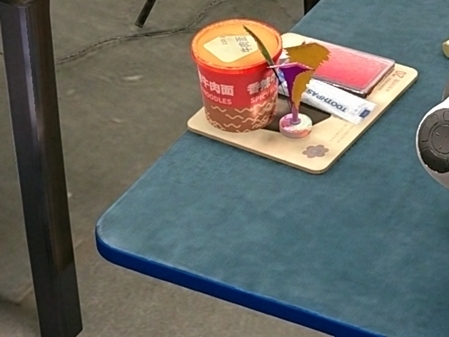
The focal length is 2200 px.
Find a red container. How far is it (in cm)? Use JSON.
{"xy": [255, 97], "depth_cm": 282.3}
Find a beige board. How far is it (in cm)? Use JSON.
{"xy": [334, 143], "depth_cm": 282.4}
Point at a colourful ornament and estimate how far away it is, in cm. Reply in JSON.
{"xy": [301, 66], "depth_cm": 273.2}
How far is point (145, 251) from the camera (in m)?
2.665
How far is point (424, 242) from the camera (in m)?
2.657
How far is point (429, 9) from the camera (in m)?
3.095
